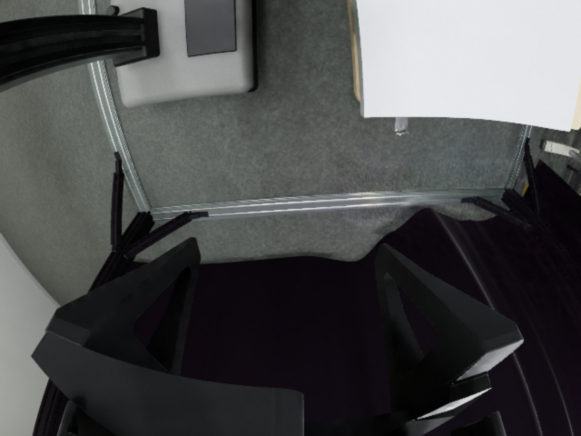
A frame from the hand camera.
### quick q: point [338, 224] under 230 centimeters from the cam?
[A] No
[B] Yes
B

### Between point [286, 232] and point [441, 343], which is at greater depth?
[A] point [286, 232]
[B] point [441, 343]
A

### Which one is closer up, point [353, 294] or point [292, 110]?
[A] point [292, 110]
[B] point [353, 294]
A

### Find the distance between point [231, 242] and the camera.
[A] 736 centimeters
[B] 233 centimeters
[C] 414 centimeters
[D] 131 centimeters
D

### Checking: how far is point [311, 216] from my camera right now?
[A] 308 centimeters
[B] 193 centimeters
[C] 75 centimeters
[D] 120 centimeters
D

